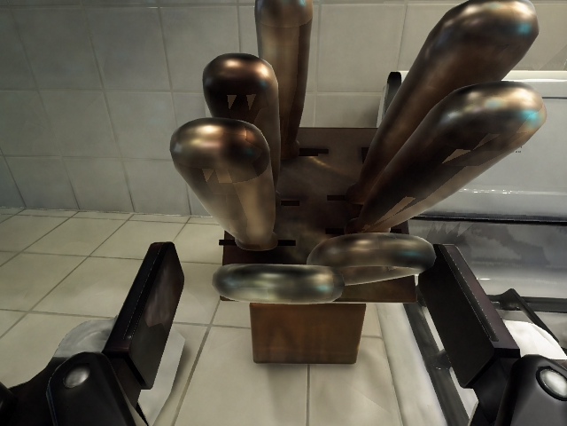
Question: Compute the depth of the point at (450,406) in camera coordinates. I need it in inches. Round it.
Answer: 11 in.

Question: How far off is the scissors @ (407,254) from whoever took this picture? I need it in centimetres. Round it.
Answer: 8 cm.

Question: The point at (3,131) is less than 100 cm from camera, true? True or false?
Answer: True.

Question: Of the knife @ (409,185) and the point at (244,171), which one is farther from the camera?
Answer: The knife @ (409,185).

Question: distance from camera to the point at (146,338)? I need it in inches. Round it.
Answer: 3 in.

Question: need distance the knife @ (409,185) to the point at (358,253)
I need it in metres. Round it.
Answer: 0.03 m.

